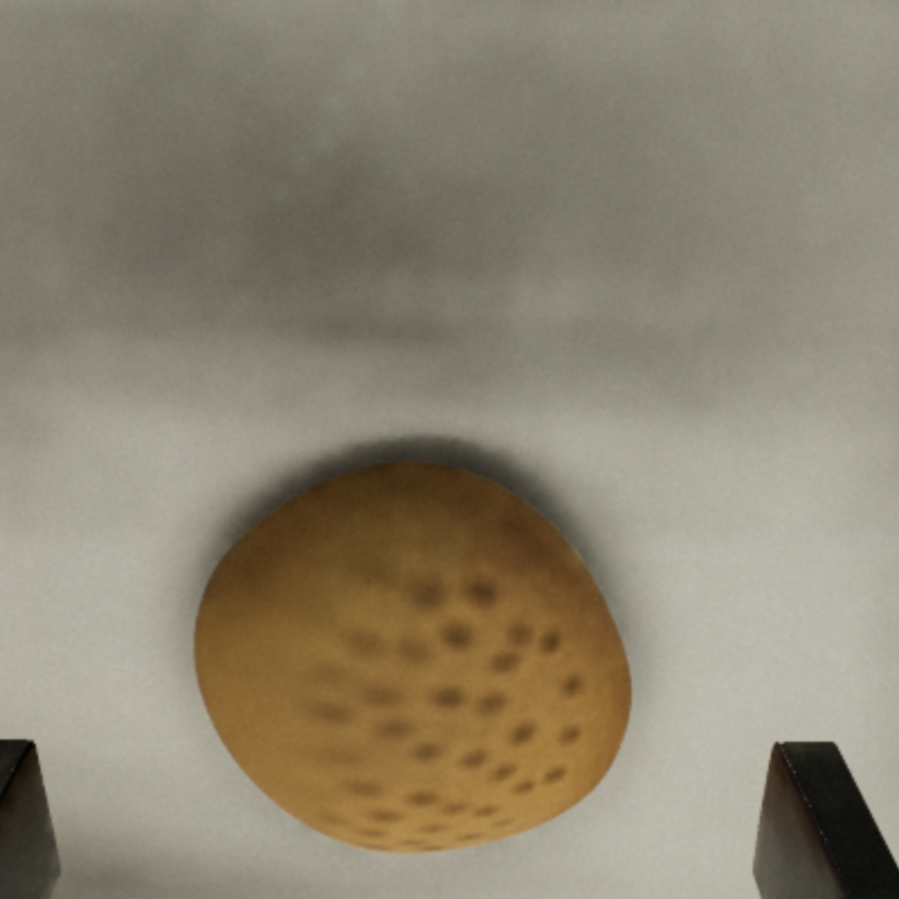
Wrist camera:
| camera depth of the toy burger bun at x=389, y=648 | 6 inches |
